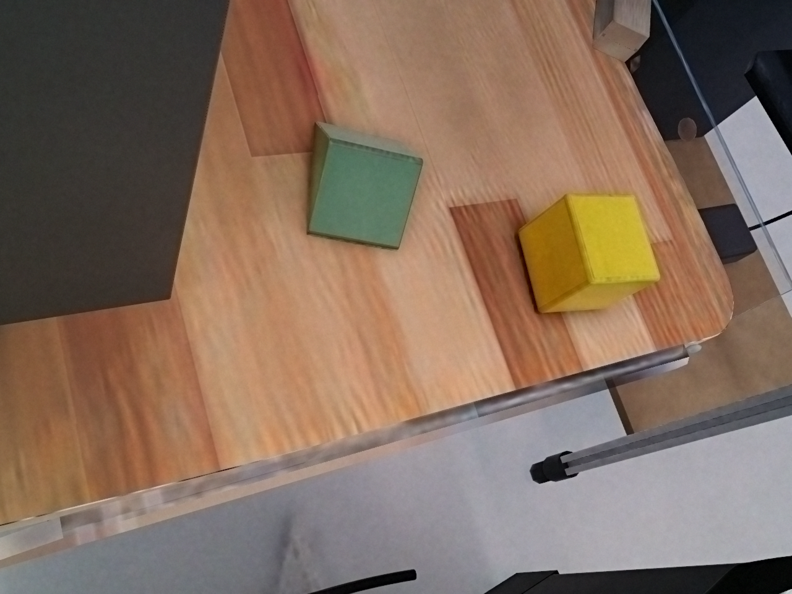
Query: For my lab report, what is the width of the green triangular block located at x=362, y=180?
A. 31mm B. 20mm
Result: A. 31mm
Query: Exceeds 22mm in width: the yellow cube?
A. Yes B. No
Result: A. Yes
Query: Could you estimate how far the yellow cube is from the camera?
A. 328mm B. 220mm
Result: B. 220mm
